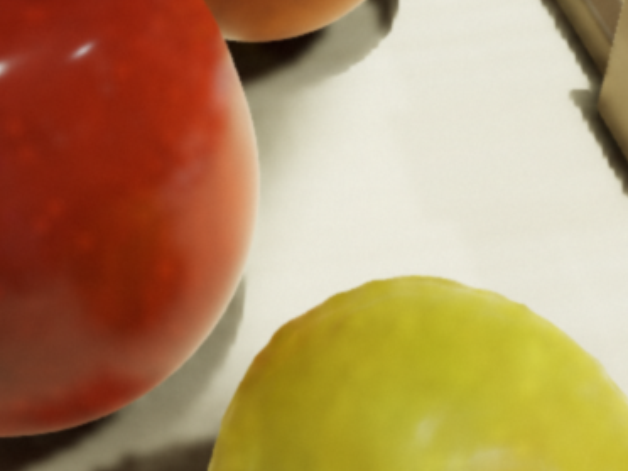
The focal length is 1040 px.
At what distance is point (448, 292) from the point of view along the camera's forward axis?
0.12 m

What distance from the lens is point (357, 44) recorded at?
0.747 feet

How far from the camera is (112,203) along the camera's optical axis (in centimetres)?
12.6

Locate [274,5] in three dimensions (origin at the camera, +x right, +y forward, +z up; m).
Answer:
(-0.008, 0.197, 0.044)

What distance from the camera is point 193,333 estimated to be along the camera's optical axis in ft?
0.48

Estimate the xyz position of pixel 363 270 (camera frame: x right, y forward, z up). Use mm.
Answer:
(9, 184, -6)

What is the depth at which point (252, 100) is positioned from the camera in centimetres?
21.6

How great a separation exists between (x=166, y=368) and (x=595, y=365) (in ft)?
0.20

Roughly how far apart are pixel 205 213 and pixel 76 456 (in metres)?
0.05

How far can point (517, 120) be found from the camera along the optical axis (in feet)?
0.69

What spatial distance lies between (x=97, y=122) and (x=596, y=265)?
0.10 m

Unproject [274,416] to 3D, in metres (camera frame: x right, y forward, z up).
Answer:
(-0.004, 0.109, -0.019)

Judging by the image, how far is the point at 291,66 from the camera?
0.22 meters

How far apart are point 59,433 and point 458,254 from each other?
7.5 centimetres

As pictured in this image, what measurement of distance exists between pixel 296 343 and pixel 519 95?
116mm

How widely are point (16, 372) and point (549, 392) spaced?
0.07 metres

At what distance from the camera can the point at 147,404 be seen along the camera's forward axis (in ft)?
0.55

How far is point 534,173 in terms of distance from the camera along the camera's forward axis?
0.657 feet
